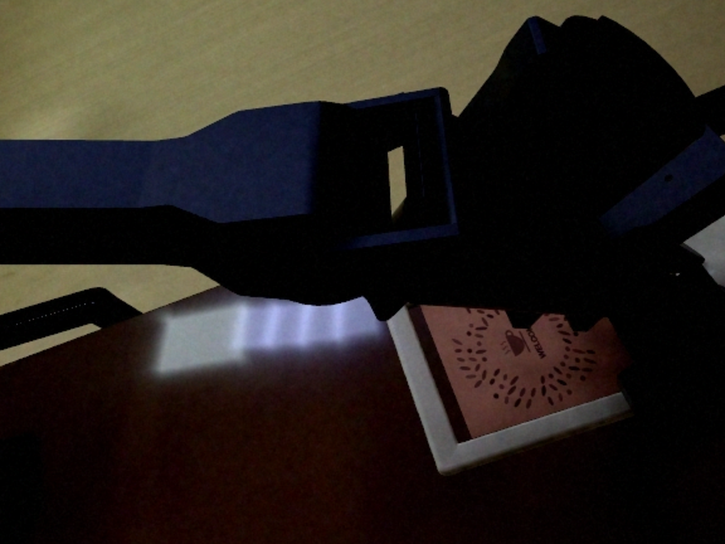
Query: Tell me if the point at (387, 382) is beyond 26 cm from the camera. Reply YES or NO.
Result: YES
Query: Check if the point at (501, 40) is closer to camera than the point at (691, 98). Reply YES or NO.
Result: NO
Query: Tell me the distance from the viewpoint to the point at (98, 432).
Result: 54.9 cm
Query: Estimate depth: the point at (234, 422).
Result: 50.2 cm
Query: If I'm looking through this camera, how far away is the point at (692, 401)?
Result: 23.7 cm
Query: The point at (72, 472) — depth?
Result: 53.5 cm
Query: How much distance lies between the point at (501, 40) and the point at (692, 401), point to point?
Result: 184.5 cm
